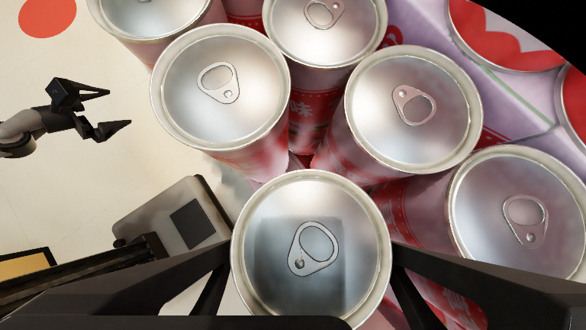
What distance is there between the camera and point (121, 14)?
0.399 ft

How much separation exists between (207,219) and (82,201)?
0.875 meters

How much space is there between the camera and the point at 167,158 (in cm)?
121.6

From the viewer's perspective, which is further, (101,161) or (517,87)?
(101,161)

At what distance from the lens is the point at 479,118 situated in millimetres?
112

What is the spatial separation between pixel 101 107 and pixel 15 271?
96.1cm

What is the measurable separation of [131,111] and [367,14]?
1.605 metres

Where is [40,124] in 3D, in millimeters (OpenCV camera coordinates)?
(-518, -84, 399)

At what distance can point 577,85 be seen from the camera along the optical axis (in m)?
0.100

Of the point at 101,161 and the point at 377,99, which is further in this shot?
the point at 101,161

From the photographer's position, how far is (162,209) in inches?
38.19

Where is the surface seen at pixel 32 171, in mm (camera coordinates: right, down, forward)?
(-1608, 40, 1199)

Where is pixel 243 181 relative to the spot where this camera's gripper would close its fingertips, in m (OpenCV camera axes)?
(-0.311, 0.050, 1.077)

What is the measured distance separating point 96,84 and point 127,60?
0.837 feet

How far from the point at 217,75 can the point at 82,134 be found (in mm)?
559

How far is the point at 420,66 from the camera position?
0.392 ft

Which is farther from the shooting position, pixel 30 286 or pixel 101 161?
pixel 101 161

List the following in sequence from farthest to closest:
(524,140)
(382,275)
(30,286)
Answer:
(30,286)
(524,140)
(382,275)

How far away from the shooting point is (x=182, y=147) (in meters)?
1.229

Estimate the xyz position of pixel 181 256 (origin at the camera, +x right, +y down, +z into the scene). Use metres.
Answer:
(-0.043, 0.035, 0.075)

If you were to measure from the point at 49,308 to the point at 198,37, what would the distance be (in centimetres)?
13.6

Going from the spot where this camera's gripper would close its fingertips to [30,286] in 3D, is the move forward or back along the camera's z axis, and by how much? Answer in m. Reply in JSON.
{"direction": "forward", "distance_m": 0.364}

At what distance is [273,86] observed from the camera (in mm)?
115

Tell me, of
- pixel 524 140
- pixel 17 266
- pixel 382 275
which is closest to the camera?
pixel 382 275

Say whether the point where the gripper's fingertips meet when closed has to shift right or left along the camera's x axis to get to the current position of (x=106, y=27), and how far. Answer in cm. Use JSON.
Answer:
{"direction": "left", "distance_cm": 12.3}

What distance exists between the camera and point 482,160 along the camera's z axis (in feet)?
0.359

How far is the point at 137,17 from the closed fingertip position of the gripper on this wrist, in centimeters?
17.7
